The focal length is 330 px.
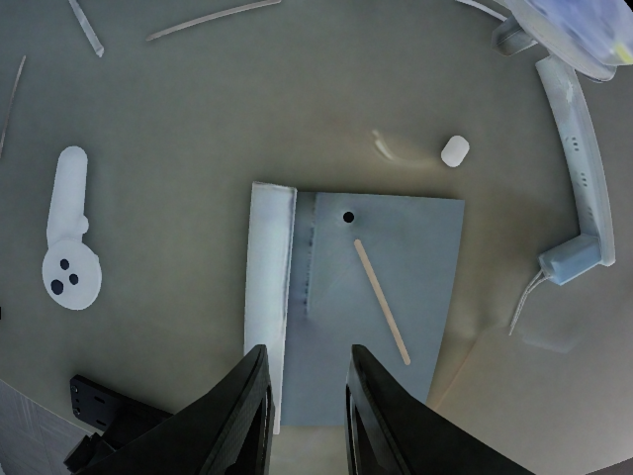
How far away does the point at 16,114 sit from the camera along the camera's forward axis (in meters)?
0.251

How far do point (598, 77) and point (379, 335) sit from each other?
0.287 metres

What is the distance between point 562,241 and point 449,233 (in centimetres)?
16.9

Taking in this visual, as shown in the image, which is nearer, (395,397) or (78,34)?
(395,397)

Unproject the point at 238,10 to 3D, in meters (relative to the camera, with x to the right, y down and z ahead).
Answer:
(-0.075, -0.218, 0.255)

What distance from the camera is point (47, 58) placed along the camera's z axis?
246mm

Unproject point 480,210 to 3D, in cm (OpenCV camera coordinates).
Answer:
(16.4, -2.7, 29.8)

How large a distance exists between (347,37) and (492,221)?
0.231m

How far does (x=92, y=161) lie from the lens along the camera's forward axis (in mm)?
268

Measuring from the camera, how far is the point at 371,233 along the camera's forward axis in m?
0.282

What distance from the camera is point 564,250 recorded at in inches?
11.34

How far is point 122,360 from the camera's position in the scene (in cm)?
29.8

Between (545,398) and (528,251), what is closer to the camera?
(528,251)

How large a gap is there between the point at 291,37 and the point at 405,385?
1.185 feet

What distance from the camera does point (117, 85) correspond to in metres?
0.260

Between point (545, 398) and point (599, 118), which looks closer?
point (599, 118)

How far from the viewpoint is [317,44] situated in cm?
26.7
